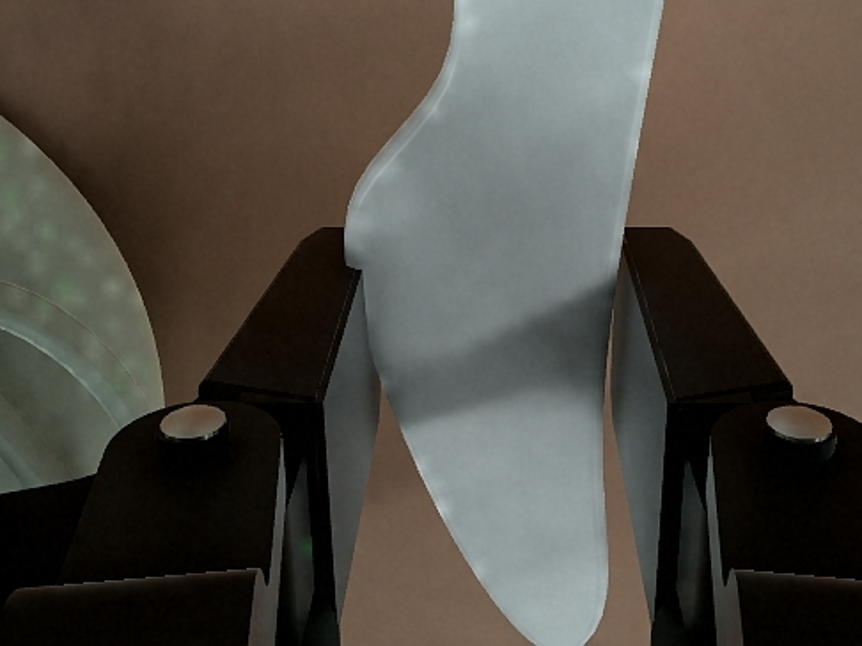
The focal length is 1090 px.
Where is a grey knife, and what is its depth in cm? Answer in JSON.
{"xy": [483, 375], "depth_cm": 11.5}
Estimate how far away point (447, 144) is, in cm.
9.9
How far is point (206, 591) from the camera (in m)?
0.054
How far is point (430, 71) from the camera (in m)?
0.334
